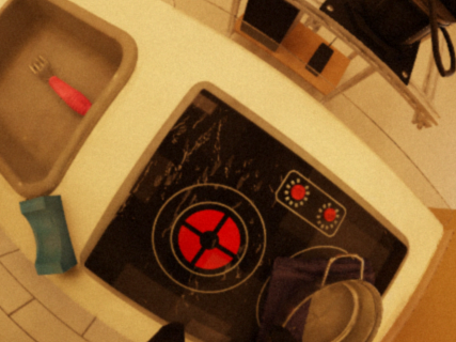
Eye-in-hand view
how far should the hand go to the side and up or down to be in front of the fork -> Left 16.2cm and up 18.3cm
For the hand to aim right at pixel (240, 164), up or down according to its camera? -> Up
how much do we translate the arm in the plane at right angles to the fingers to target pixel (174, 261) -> Left 4.0cm and up 3.6cm
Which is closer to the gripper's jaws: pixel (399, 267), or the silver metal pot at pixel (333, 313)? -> The silver metal pot
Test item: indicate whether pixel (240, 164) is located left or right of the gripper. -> Right
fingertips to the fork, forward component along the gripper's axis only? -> 8.9cm
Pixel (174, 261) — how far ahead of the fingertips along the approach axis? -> 5.1cm
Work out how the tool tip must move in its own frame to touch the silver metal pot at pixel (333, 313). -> Right 9.7cm, down 2.1cm and forward 5.4cm
